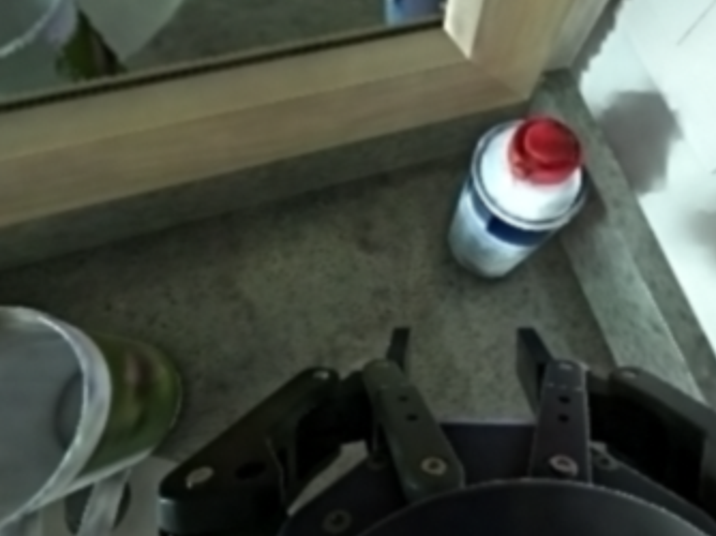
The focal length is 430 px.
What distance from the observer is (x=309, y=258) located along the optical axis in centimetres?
33.1

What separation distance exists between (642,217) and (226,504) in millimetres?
258

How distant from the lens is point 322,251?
331 millimetres

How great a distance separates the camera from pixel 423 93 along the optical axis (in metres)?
0.227

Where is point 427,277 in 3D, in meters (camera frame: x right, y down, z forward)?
(0.061, 0.004, 0.318)

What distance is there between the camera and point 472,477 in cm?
9.3

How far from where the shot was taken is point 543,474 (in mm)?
82

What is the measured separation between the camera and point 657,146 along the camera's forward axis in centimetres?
20.6

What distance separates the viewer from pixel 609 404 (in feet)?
0.403

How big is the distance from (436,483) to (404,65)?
190 millimetres

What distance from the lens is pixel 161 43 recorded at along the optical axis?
0.615ft

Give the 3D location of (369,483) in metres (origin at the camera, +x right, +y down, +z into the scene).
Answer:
(0.006, 0.044, 0.096)

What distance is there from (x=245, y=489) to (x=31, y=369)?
246 mm

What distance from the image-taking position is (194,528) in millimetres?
98

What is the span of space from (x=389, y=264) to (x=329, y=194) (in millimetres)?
75

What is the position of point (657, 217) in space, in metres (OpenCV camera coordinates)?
(0.185, -0.031, 0.224)

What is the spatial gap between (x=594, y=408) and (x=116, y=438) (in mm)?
224
